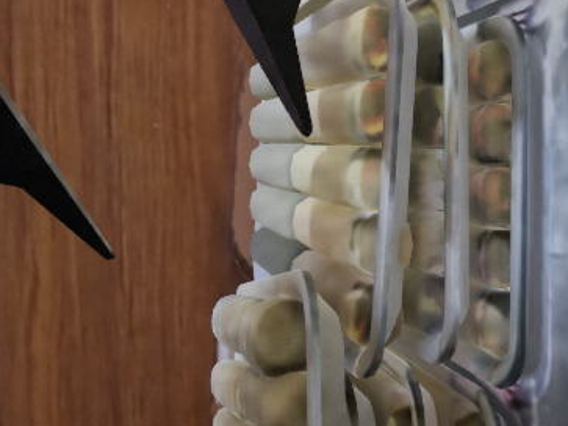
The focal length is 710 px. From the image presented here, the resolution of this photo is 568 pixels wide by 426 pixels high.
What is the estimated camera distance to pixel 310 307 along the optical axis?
8.32 inches

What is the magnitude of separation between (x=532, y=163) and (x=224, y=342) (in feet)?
0.540

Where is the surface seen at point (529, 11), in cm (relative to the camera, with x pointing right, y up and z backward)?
(9.7, 7.9, -27.8)

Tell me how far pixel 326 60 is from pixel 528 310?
0.394ft

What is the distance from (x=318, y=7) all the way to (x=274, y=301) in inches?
7.37

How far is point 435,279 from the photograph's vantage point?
0.267m

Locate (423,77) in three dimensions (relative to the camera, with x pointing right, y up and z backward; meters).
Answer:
(0.051, 0.050, -0.261)

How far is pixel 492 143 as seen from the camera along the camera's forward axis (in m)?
0.266

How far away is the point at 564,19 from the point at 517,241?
0.083m

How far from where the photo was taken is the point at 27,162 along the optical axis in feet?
0.521

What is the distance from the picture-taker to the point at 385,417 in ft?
0.966

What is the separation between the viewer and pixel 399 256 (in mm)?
247

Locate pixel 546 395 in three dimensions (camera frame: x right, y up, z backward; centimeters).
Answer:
(10.1, -7.0, -27.7)

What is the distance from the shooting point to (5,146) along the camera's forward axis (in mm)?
156

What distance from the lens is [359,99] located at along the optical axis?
0.242m

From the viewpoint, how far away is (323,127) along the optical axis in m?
0.275
